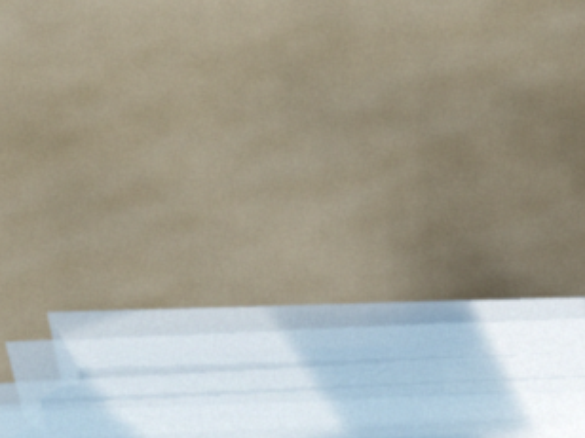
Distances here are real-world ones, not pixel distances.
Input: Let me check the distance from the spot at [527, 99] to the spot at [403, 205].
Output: 19 mm
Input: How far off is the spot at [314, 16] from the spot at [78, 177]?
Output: 32 mm
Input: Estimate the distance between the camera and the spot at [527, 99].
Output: 89 mm
